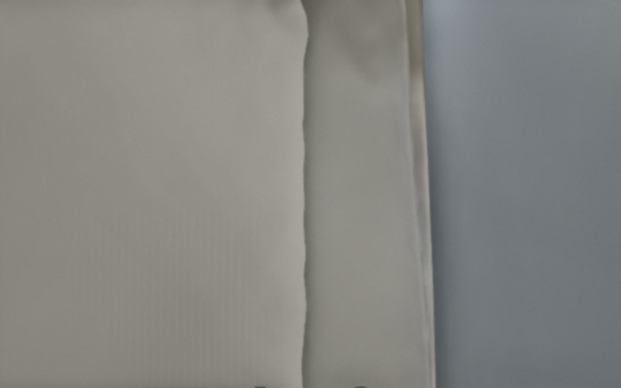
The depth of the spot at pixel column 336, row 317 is 12 centimeters.
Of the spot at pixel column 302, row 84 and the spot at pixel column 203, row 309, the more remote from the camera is the spot at pixel column 302, row 84.
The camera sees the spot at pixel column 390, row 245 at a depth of 13 centimeters.
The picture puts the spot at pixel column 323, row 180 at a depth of 13 centimeters.
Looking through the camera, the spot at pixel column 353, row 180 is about 13 centimeters away.
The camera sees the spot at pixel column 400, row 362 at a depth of 12 centimeters.
